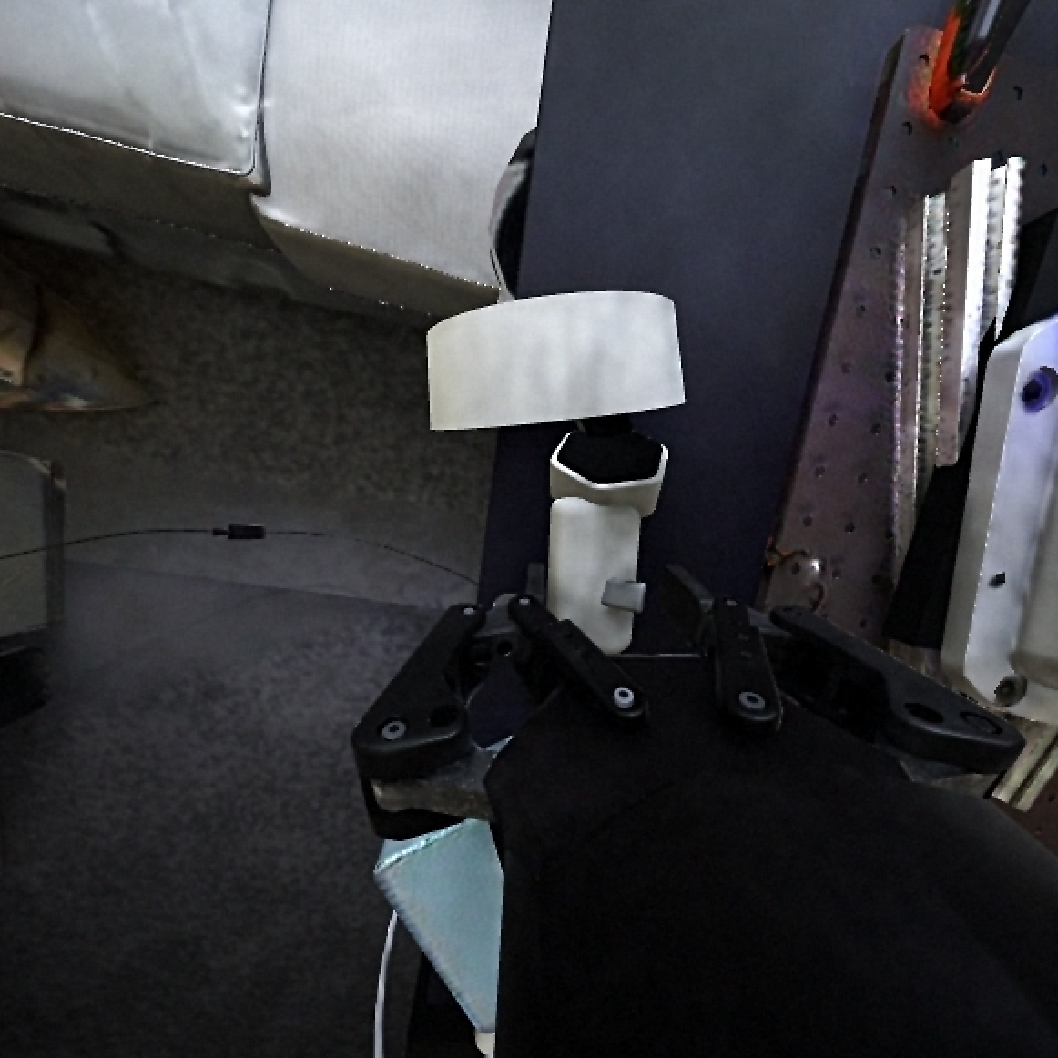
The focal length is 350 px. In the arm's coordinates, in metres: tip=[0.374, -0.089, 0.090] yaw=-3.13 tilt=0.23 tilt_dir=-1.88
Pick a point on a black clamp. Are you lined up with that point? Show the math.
Black clamp: pixel (969, 42)
Going straight down, the gripper lands at: (598, 576)
Error right in the image: about 0.142 m
Error up in the image: about 0.219 m
Image right, in the arm's axes = (cos(yaw), sin(yaw)) = (cos(-3.13), sin(-3.13)) = (-1.000, -0.012)
Image up, in the arm's axes = (-sin(yaw), cos(yaw)) = (0.012, -1.000)
Move = error right * image right + error up * image up = 0.142 * (-1.000, -0.012) + 0.219 * (0.012, -1.000) = (-0.139, -0.221) m
Goal = tip + move = (0.374, -0.089) + (-0.139, -0.221) = (0.235, -0.310) m
Distance to move = sqrt((-0.139)^2 + (-0.221)^2) = 0.261 m
Lined up (within 0.02 m)? 0.261 >= 0.02, so no
